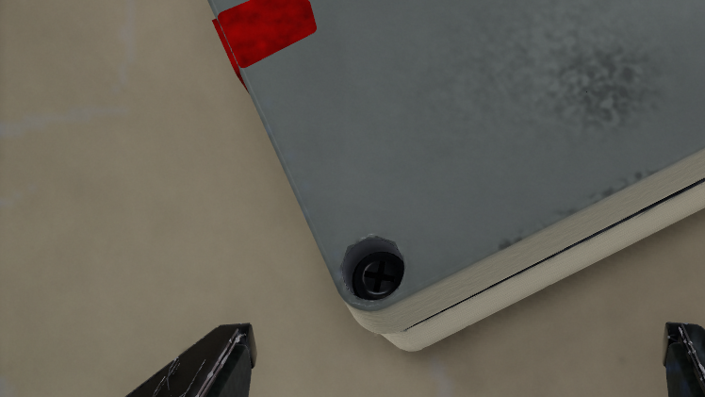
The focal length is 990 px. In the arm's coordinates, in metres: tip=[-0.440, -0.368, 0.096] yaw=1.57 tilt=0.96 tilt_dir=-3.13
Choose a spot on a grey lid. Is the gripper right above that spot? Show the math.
Grey lid: pixel (432, 40)
Where the gripper would land: (474, 381)
Error right in the picture ≈ -0.005 m
Error up in the picture ≈ 0.042 m
Picture right, in the arm's axes = (cos(yaw), sin(yaw)) = (cos(1.57), sin(1.57)) = (0.001, 1.000)
Picture up, in the arm's axes = (-sin(yaw), cos(yaw)) = (-1.000, 0.001)
Move = error right · picture right + error up · picture up = -0.005 · (0.001, 1.000) + 0.042 · (-1.000, 0.001) = (-0.042, -0.005) m
Goal = tip + move = (-0.440, -0.368) + (-0.042, -0.005) = (-0.482, -0.373) m
Distance to move = √((-0.042)² + (-0.005)²) = 0.042 m
Lined up (within 0.02 m)? 0.042 ≥ 0.02, so no
